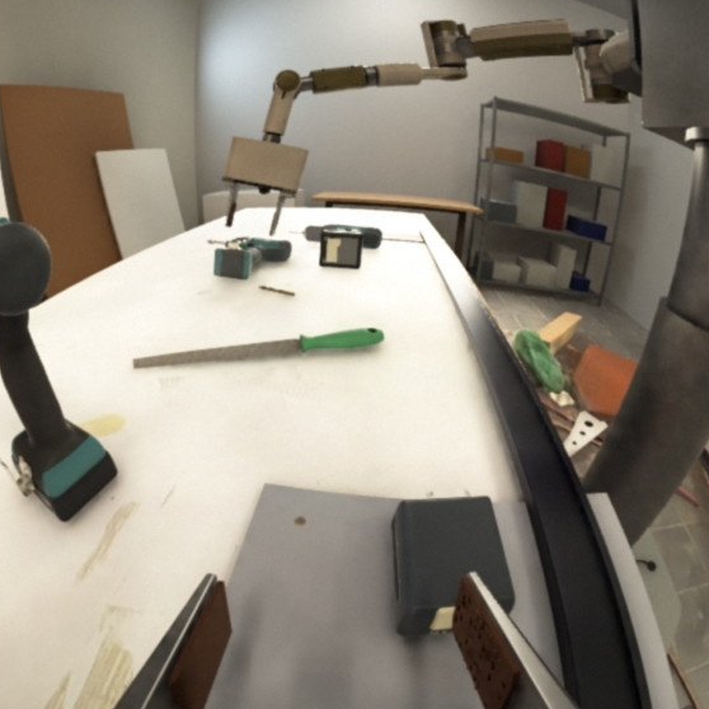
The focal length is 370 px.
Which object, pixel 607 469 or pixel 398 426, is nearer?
pixel 398 426

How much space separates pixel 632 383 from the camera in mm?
427

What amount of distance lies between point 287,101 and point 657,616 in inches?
50.52

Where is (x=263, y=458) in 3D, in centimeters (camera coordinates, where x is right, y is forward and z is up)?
(-7.2, 28.5, -8.3)

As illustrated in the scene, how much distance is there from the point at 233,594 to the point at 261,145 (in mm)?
682

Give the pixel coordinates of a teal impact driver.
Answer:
(271, 250)

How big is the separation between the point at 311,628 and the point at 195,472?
0.155 metres

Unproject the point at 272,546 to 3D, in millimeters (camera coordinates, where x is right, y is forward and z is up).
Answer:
(-50, 207, -120)

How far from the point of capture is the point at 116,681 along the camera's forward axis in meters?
0.114

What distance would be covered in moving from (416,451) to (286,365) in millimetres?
183

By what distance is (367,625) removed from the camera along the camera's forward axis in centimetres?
16.5

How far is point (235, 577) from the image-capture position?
0.605ft

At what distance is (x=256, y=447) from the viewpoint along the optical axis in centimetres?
29.5

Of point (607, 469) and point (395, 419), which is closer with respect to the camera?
point (395, 419)

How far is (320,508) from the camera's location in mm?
237

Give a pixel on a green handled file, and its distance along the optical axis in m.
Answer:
(342, 336), 0.437 m

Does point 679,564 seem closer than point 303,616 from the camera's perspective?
No

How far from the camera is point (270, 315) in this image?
53.2cm

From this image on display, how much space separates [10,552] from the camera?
0.159 metres
